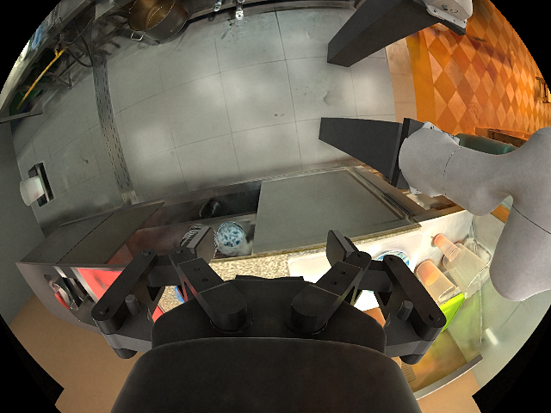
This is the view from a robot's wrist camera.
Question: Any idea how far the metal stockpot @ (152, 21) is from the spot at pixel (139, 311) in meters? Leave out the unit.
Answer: 1.427

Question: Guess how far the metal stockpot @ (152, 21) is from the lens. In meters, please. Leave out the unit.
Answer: 0.682

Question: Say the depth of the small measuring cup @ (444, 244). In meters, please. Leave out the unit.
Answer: 0.485

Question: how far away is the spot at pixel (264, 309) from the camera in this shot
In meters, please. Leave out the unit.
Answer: 0.068

